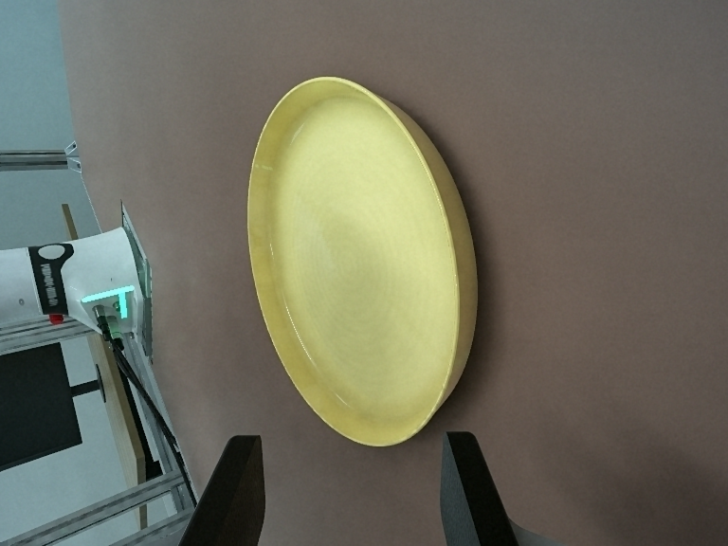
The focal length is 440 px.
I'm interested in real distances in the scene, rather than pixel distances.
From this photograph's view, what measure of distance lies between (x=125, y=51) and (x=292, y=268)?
1.558ft

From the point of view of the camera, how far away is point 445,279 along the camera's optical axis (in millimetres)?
181

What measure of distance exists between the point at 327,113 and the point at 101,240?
0.659 metres

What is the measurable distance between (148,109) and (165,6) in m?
0.147

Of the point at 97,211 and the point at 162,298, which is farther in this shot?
the point at 97,211

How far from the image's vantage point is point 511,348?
0.543 feet

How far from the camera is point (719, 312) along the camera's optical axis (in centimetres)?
11.2

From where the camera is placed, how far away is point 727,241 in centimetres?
10.8

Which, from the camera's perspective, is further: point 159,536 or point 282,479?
point 159,536

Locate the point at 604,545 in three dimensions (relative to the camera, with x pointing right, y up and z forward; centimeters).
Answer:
(8.2, -9.3, 14.9)

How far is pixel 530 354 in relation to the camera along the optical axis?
159 mm

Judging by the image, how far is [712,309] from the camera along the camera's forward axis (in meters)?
0.113

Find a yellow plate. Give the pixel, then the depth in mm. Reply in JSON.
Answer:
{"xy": [346, 209], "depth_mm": 229}

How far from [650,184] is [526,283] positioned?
50 mm

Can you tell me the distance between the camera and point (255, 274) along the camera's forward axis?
301 millimetres

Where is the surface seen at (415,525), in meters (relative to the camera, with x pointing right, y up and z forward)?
(0.028, -0.136, 0.236)

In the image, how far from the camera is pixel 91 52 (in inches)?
30.19

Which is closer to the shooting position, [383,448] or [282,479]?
[383,448]
